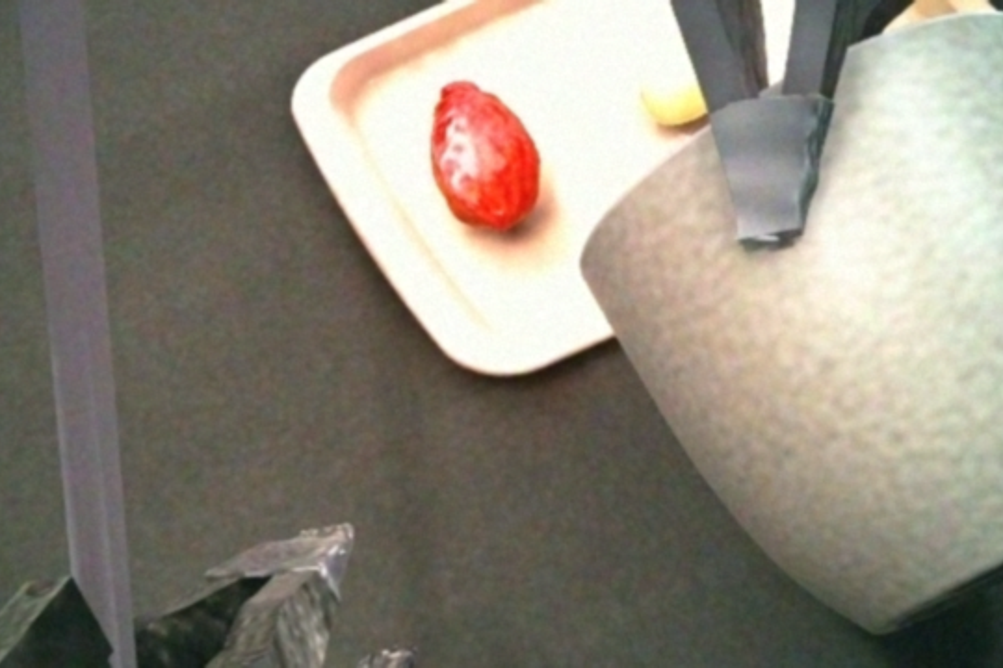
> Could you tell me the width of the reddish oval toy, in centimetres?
3.4
